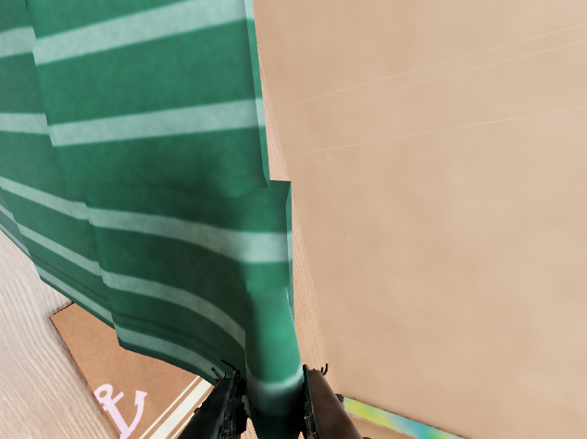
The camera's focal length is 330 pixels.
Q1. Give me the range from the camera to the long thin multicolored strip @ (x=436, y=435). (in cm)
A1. I'd estimate 68.9 cm.

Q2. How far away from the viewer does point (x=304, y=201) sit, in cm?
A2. Somewhere near 67.3 cm.

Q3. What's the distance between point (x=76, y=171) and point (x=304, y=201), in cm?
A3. Best guess: 56.8 cm.

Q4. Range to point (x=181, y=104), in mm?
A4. The camera is 92 mm from point (x=181, y=104).

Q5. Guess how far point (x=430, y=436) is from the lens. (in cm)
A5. Around 69.9 cm.

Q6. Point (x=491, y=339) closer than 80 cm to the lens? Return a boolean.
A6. true

